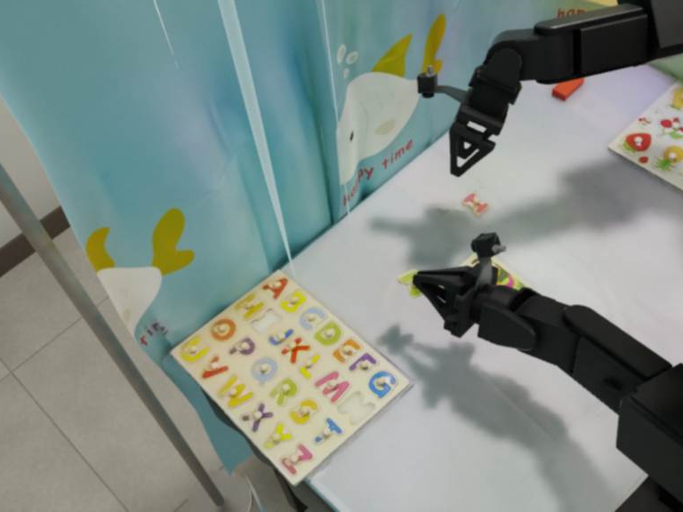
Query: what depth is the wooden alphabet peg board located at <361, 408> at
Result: About 113.4 cm.
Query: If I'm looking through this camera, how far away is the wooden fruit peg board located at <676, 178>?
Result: It's 131.2 cm away.
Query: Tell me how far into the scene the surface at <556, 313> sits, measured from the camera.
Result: Estimated at 101.0 cm.
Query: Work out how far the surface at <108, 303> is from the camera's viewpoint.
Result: The depth is 217.1 cm.
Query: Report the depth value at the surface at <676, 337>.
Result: Maybe 115.7 cm.
